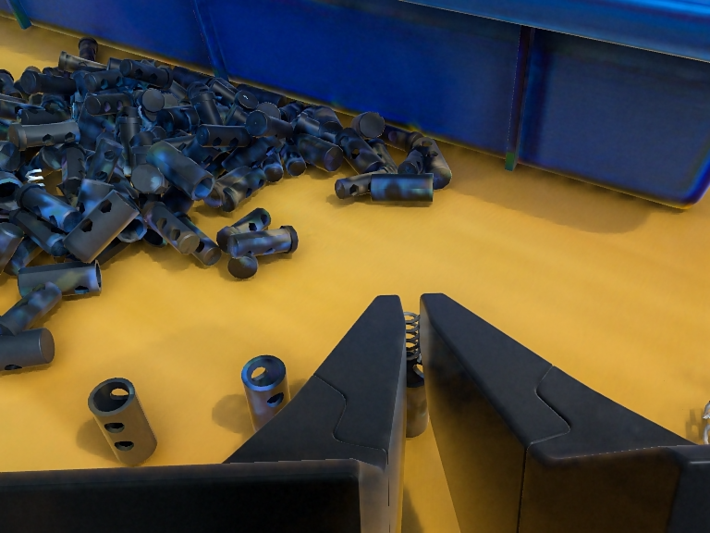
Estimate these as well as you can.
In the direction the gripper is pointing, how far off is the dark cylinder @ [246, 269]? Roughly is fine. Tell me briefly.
About 5 centimeters, forward only.
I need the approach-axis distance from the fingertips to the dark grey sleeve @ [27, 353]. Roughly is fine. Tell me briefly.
Around 2 centimeters forward.
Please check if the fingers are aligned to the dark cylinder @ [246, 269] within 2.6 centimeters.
No.
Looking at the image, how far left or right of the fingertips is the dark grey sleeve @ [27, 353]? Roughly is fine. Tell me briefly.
8 centimeters left or so.
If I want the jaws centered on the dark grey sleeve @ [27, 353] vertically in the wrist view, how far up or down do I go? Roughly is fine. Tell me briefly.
A correction of 2 centimeters down.
